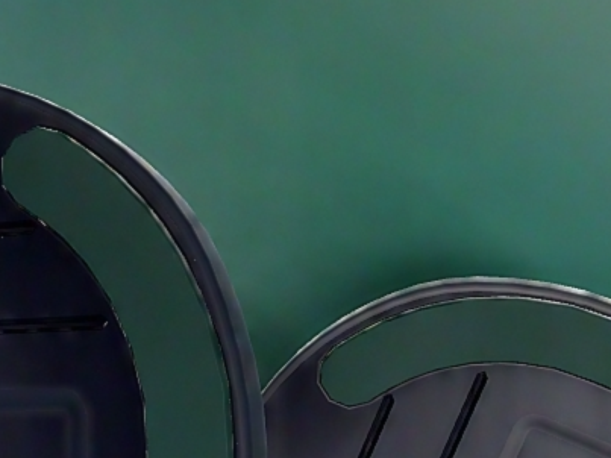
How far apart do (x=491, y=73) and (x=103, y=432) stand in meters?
0.117

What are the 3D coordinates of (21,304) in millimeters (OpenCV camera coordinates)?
(-24, 6, 157)

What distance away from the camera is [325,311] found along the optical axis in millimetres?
250

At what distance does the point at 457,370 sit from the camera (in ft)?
0.678

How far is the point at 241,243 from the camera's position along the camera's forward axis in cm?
25.1

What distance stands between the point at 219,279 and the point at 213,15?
10.9cm

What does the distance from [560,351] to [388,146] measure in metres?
0.058

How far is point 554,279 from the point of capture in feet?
0.824

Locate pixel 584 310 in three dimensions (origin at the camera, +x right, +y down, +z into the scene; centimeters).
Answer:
(3.0, 0.9, 20.4)

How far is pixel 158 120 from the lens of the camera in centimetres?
25.4

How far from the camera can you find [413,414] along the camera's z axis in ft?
0.682

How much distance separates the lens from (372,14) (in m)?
0.257

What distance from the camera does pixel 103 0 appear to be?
256 millimetres

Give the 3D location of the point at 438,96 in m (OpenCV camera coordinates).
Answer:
(0.018, -0.018, 0.255)

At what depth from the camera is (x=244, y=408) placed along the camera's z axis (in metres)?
0.150
